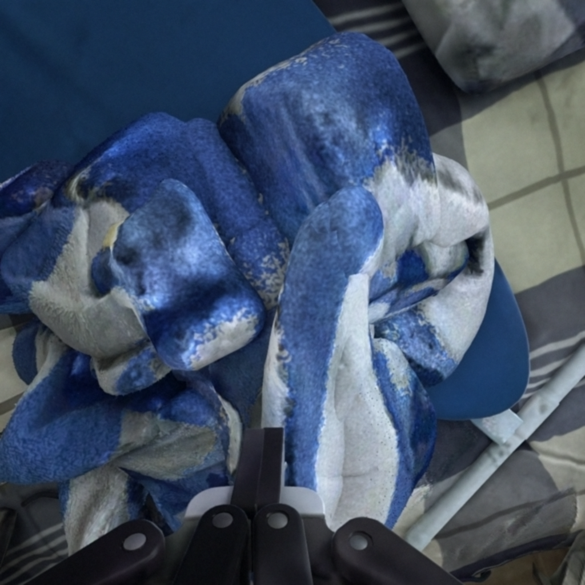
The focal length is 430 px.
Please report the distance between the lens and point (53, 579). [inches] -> 3.4 inches
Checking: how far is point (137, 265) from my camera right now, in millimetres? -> 233 millimetres
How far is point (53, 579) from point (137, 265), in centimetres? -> 16.7 centimetres
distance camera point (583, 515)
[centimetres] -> 45.9 centimetres
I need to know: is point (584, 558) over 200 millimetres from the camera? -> Yes
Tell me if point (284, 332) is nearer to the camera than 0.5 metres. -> Yes
